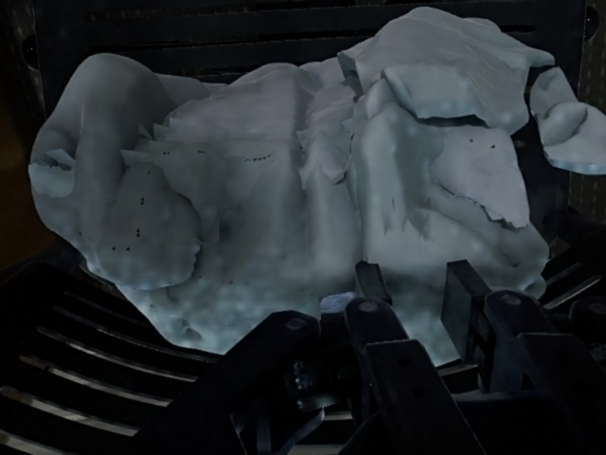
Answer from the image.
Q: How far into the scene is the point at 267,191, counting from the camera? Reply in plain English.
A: Approximately 16.5 centimeters.
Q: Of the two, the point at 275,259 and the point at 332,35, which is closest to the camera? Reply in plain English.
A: The closer one is the point at 275,259.
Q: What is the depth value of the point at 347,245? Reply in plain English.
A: Estimated at 15.4 centimeters.
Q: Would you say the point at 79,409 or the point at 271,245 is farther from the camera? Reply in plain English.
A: The point at 79,409 lies farther out.
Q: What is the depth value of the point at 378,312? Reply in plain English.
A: That's 12.1 centimeters.
